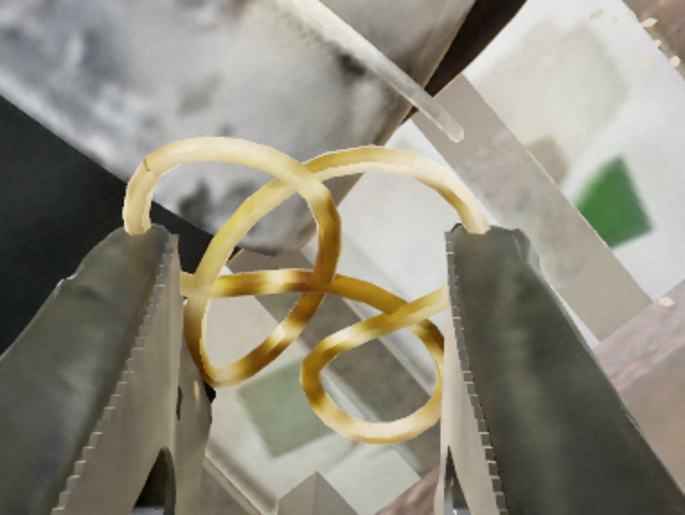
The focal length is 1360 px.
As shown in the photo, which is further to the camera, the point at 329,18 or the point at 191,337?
the point at 329,18

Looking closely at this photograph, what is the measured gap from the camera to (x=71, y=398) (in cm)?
6.7

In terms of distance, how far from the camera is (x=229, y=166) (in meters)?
0.142

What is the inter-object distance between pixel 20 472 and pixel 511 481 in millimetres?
22

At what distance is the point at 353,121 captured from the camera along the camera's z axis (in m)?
0.146

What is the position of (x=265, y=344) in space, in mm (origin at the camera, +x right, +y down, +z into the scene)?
(-5, 6, 94)

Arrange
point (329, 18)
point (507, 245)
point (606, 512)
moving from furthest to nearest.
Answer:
point (329, 18), point (507, 245), point (606, 512)

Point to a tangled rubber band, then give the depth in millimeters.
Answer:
[218, 285], 89 millimeters

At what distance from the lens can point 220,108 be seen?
14.0cm

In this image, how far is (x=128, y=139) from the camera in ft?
0.455

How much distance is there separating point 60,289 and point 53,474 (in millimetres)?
20

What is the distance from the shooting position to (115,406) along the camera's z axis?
0.068 meters

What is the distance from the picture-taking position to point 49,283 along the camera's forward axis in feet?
0.515

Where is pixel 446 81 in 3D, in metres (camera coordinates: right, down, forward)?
(0.012, -0.021, 0.162)

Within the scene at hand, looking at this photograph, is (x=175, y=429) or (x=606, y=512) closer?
(x=606, y=512)

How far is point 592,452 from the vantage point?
62 mm

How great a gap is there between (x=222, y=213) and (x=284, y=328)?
0.053 metres

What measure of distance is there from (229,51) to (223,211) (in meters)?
0.017
